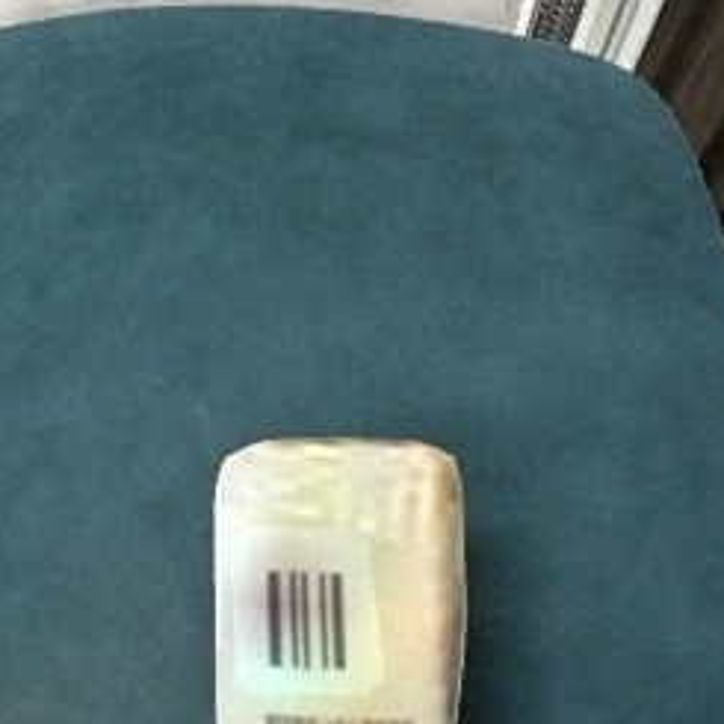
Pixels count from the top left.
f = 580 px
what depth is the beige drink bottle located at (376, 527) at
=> 4.6 inches.
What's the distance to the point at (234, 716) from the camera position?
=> 3.8 inches.
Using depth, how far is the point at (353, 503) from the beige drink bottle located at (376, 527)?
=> 0.3 inches.
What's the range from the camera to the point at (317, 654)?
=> 4.1 inches.
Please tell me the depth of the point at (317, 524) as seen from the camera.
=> 4.5 inches.
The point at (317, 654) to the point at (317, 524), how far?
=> 1.1 inches.
